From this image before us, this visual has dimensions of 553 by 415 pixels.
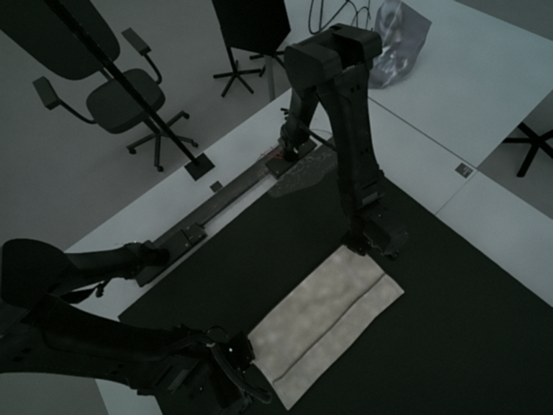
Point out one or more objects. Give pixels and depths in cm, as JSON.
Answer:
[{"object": "towel", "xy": [365, 289], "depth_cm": 55.3}, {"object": "clear plastic bag", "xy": [287, 184], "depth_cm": 67.1}]

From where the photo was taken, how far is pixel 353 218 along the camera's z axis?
1.352 feet

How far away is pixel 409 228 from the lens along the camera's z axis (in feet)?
1.984

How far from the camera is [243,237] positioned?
0.638 m

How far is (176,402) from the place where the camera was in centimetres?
50.7

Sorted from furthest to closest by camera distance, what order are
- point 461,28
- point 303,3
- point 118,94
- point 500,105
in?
1. point 118,94
2. point 303,3
3. point 461,28
4. point 500,105

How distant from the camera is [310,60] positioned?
25.3 centimetres

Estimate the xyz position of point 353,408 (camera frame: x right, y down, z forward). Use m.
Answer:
(0.197, 0.516, 0.475)

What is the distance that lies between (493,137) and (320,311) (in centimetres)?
90.9

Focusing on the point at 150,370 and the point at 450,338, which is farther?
the point at 450,338

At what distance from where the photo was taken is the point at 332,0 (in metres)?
1.041

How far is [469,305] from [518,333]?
4.81 inches

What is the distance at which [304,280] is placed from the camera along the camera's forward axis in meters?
0.561

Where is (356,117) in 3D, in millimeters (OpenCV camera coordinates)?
(122, -138, 281)

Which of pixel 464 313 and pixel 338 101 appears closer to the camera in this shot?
pixel 338 101

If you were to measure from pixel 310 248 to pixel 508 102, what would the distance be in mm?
1001

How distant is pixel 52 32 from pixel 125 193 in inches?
40.49

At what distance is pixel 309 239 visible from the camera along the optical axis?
0.618 metres
